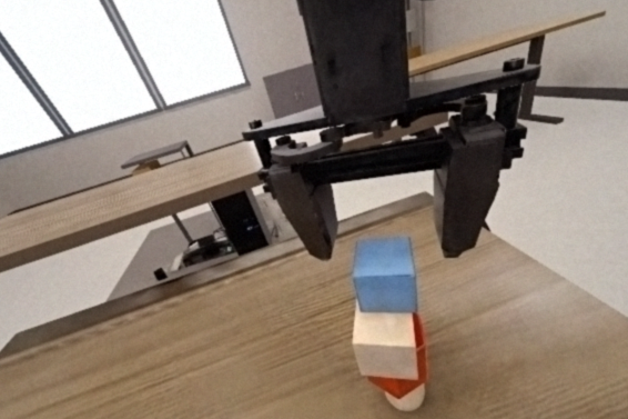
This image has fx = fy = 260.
How about the blue cube at 395,269, does it exceed 0.041m across?
[a] No
[b] Yes
=> a
What depth would a depth sensor at the camera report for the blue cube at 395,269?
[a] 0.071m
[b] 0.122m
[c] 0.023m
[d] 0.041m
=> b
